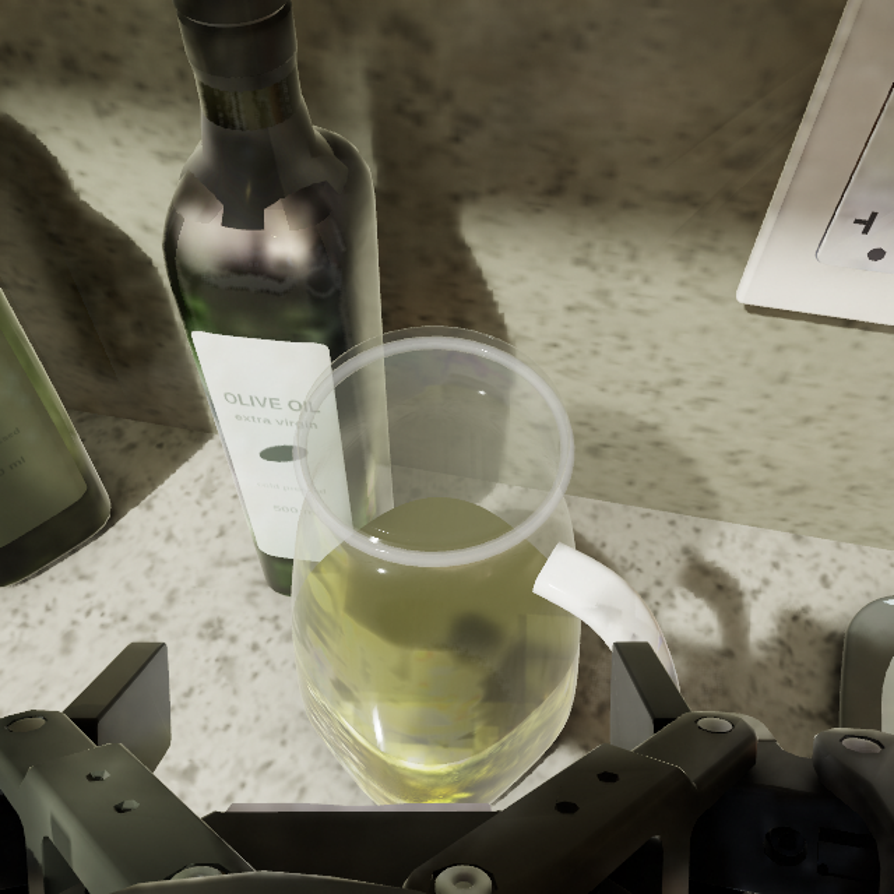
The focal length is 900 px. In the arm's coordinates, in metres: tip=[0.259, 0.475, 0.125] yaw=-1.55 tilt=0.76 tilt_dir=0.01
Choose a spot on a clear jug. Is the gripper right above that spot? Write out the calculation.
Clear jug: at (460, 707)
Going straight down, the gripper lands at: (415, 857)
Error right in the picture ≈ 0.015 m
Error up in the picture ≈ 0.019 m
Picture right, in the arm's axes = (cos(yaw), sin(yaw)) = (cos(-1.55), sin(-1.55)) = (0.021, -1.000)
Picture up, in the arm's axes = (-sin(yaw), cos(yaw)) = (1.000, 0.021)
Move = error right × picture right + error up × picture up = 0.015 × (0.021, -1.000) + 0.019 × (1.000, 0.021) = (0.019, -0.015) m
New position = tip + move = (0.259, 0.475) + (0.019, -0.015) = (0.278, 0.460) m
Distance to move = √(0.019² + (-0.015)²) = 0.024 m
Lined up (within 0.02 m)? 0.024 ≥ 0.02, so no
